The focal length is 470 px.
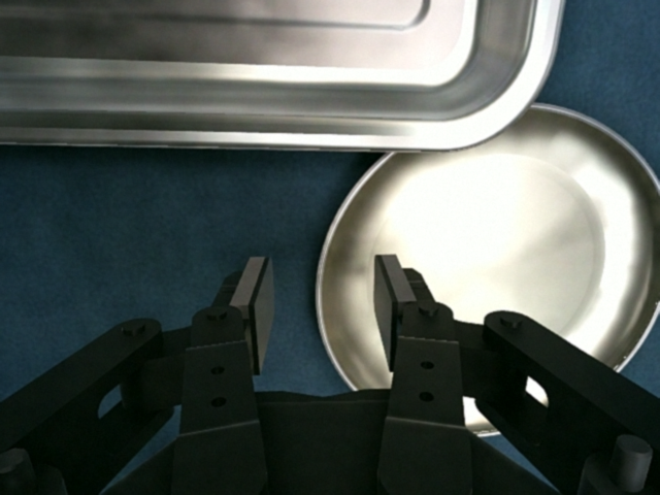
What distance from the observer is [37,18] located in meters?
0.145

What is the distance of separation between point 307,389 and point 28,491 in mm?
134

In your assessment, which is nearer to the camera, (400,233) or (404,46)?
(404,46)

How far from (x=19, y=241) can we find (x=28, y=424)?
113mm

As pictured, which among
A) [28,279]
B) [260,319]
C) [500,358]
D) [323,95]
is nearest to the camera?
[500,358]

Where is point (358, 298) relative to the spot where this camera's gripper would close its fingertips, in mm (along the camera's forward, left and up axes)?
(31, -13, -7)

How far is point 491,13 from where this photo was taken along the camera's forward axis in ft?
0.496

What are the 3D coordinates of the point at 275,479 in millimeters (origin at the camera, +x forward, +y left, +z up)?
(70, 8, -35)

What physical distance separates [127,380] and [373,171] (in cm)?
9.7

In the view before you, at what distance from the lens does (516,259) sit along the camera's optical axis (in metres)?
0.187

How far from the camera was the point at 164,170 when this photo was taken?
0.542 ft

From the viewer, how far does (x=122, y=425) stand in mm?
107

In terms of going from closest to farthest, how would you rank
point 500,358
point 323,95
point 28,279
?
point 500,358 < point 323,95 < point 28,279

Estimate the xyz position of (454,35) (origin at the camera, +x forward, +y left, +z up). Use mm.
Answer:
(156, -42, 71)

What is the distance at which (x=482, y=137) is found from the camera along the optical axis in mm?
151

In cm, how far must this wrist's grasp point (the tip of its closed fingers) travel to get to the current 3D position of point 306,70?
7.3

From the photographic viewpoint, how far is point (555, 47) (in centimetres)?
14.3

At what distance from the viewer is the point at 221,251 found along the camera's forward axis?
0.177m

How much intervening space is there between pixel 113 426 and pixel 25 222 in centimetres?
9.9

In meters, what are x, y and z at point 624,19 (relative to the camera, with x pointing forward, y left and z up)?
(0.160, -0.101, 0.078)

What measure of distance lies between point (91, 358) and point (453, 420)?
0.074m

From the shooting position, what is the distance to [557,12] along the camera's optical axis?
140mm

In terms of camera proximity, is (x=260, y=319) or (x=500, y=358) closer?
(x=500, y=358)

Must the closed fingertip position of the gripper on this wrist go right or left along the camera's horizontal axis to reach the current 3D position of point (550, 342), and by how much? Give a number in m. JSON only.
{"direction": "right", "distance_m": 0.050}

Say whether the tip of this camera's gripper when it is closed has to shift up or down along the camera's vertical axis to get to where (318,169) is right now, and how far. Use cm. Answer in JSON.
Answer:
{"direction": "up", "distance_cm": 4.2}

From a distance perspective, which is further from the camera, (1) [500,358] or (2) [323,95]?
(2) [323,95]

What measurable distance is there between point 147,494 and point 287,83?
0.419 ft
